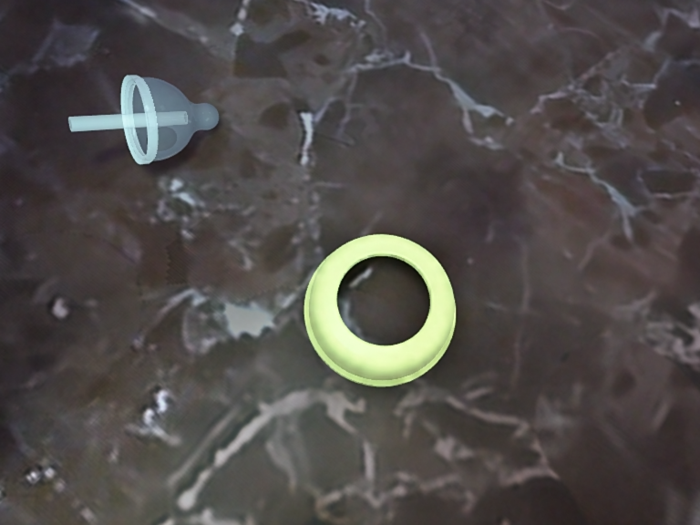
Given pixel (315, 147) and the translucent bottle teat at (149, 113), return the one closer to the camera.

The translucent bottle teat at (149, 113)

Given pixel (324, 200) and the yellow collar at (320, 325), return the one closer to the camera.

The yellow collar at (320, 325)

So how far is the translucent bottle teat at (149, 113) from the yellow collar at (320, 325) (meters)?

0.111 meters

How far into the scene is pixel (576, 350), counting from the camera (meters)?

0.250 meters

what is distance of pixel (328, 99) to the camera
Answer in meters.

0.284 meters

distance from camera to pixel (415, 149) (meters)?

0.277 meters

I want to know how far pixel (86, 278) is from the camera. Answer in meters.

0.251 meters

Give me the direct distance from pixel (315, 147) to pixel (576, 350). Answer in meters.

0.147 meters

